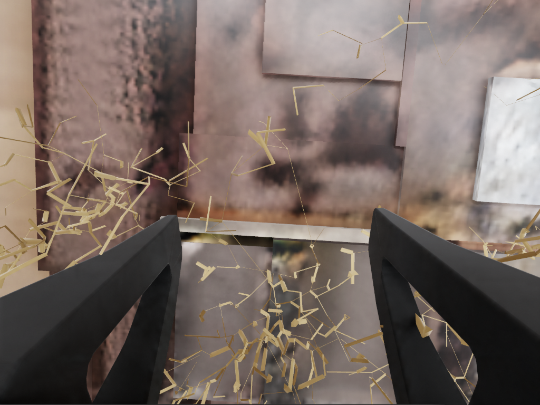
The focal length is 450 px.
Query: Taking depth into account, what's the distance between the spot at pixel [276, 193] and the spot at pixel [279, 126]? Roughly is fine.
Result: 3 centimeters
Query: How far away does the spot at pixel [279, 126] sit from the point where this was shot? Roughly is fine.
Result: 20 centimeters
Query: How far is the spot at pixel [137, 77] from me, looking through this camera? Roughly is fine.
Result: 20 centimeters
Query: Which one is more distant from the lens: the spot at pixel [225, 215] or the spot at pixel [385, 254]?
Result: The spot at pixel [225, 215]
